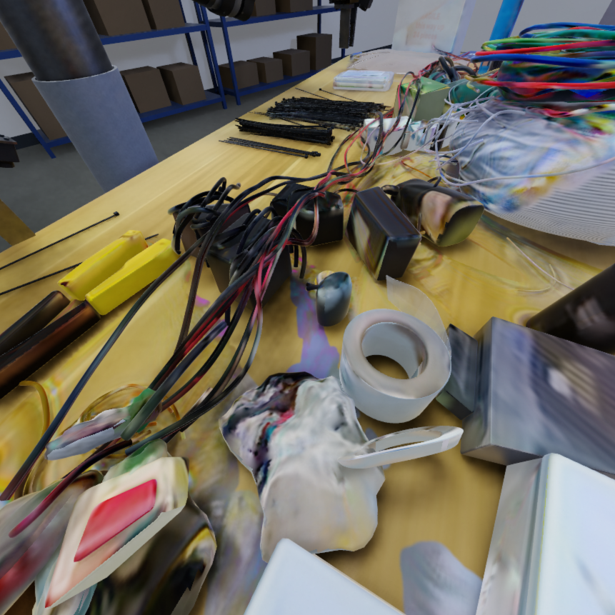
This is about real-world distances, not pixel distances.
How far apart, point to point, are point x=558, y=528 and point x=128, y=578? 19.0 cm.
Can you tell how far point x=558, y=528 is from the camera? 10.9 cm.
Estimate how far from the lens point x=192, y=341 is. 16.9 cm.
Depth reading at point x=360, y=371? 15.6 cm.
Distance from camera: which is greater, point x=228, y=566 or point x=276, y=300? Point x=276, y=300.
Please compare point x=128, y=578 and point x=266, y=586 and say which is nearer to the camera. Point x=266, y=586.
